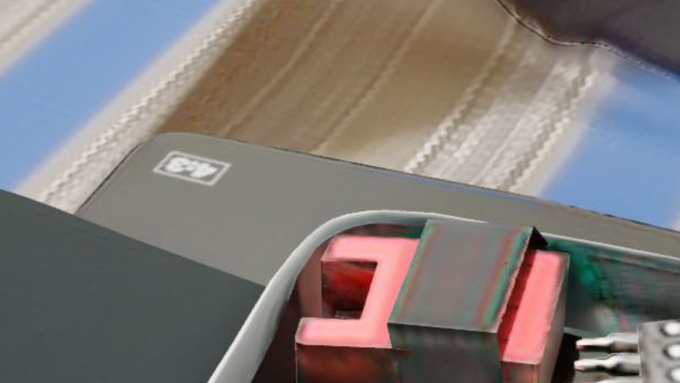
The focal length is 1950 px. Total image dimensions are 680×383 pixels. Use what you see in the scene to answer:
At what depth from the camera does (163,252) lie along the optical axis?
15.40 inches

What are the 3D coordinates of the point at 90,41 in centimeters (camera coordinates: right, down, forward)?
(-12.1, -7.2, 94.3)

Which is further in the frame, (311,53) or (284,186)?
(311,53)

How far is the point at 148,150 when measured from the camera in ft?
2.29

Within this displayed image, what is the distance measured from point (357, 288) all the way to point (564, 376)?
0.133 ft

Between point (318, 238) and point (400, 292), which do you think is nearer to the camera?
point (400, 292)

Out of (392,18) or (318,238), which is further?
(392,18)

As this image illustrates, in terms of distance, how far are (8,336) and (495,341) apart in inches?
3.94

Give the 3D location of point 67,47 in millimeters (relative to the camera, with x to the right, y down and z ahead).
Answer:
(-131, -69, 938)

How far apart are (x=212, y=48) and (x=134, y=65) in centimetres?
4.0

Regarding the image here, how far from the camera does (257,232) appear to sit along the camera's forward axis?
662 millimetres

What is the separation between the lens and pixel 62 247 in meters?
0.39

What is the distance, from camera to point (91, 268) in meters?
0.39

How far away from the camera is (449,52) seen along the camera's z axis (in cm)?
94.2

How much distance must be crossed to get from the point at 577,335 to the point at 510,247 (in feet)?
0.09

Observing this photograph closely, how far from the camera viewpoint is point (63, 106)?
2.944 ft

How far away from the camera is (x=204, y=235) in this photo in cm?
66.0
